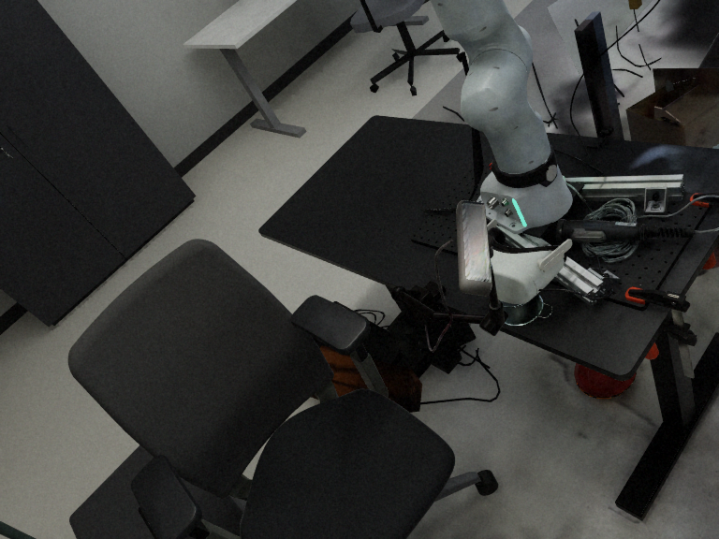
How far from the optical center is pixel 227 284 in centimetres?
138.5

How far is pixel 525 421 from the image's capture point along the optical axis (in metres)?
1.807

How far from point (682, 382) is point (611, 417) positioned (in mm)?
310

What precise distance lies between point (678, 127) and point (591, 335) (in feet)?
2.677

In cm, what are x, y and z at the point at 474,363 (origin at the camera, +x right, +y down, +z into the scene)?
(39.9, 32.7, 203.8)

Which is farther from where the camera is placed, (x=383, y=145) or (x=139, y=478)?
(x=383, y=145)

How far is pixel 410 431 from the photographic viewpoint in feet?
4.498

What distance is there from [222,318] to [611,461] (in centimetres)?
112.4

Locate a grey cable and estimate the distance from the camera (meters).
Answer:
(597,212), 1.246 meters

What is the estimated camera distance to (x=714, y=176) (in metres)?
1.216

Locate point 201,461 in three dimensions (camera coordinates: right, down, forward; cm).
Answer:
(-37.8, 46.1, 140.5)

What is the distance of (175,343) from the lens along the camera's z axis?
4.471ft

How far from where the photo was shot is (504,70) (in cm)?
102.0

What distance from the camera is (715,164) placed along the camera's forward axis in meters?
1.237

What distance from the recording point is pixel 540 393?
1.849 m

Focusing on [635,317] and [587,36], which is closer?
[635,317]

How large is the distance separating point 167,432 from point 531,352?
3.928 feet

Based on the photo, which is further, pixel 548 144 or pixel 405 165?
pixel 405 165
